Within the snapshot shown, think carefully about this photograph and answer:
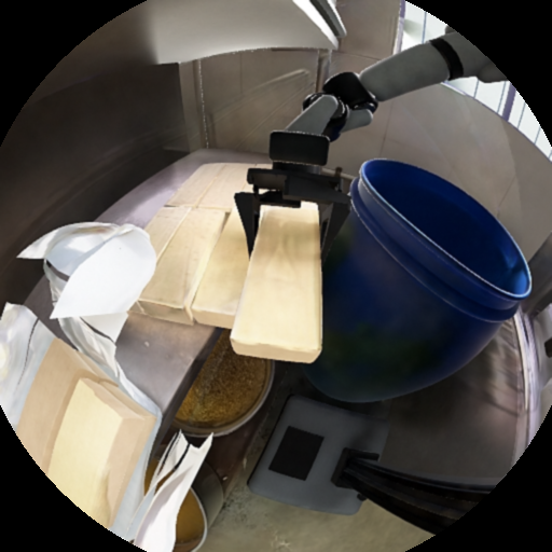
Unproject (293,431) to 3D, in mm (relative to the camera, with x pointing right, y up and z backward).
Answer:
(67, -585, -635)

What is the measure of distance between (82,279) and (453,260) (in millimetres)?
363

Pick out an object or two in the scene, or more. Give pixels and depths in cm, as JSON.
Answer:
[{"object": "cream tofu block", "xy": [162, 225], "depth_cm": 34.5}, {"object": "cream rectangular block", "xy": [277, 295], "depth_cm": 19.3}]

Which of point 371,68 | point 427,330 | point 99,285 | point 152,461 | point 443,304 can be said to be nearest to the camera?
point 99,285

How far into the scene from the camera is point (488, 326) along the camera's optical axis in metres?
0.217

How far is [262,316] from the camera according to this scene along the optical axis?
179 mm

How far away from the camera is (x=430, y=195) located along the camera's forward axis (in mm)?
522

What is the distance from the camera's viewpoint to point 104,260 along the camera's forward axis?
115 mm

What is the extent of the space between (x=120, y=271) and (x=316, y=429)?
83.2 centimetres

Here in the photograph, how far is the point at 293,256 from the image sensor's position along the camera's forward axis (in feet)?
0.744

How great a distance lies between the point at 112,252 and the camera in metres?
0.127

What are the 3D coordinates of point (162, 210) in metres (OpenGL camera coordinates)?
(-0.235, 0.135, -0.375)

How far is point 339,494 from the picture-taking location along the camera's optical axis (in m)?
0.457

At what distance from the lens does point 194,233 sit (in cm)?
33.5

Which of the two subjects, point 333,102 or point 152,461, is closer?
point 333,102

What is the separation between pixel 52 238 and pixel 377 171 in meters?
0.670

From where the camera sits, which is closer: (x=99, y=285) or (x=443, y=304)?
(x=99, y=285)

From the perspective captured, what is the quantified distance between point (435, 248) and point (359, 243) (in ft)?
0.478
